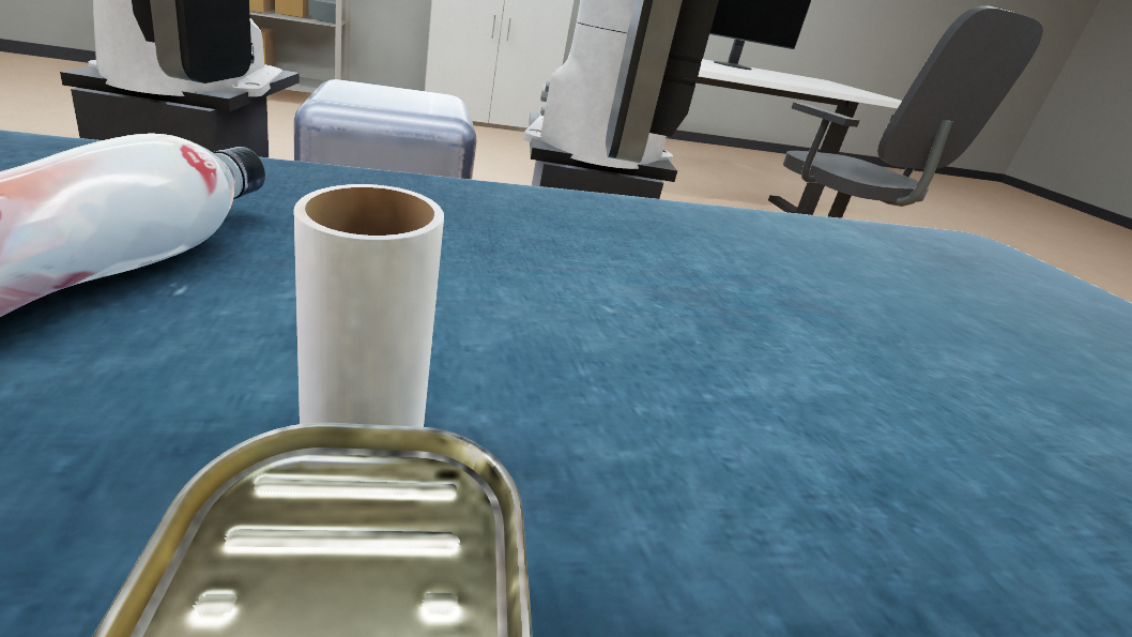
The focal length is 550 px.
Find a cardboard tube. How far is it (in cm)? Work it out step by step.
Position in the image: (376, 354)
Edges: (296, 302), (435, 306)
Span in pixels = √((435 - 296)² + (306 - 302)²) = 139 px
True span ≈ 4.4 cm
Distance from the camera = focal length × true span / span in pixels = 550 × 4.4 / 139 = 17.4 cm
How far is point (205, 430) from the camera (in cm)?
20.6
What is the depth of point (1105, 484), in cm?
26.7
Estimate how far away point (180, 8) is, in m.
0.104
